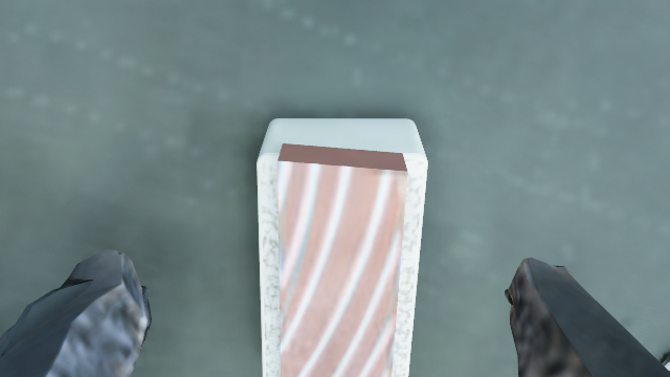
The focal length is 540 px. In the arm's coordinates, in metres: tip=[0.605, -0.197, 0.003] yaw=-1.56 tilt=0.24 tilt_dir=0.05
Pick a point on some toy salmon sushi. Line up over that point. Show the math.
Toy salmon sushi: pixel (354, 297)
Going straight down, the gripper lands at: (328, 234)
Offset right in the picture ~ 0.005 m
Offset up in the picture ~ -0.016 m
Picture right, in the arm's axes = (cos(yaw), sin(yaw)) = (cos(-1.56), sin(-1.56)) = (0.011, -1.000)
Picture up, in the arm's axes = (-sin(yaw), cos(yaw)) = (1.000, 0.011)
Move = offset right * picture right + offset up * picture up = 0.005 * (0.011, -1.000) + (-0.016) * (1.000, 0.011) = (-0.016, -0.005) m
Goal = tip + move = (0.605, -0.197) + (-0.016, -0.005) = (0.589, -0.202) m
Length of the move = sqrt((-0.016)**2 + (-0.005)**2) = 0.017 m
Lined up before the move (within 0.02 m)? 0.017 < 0.02, so yes
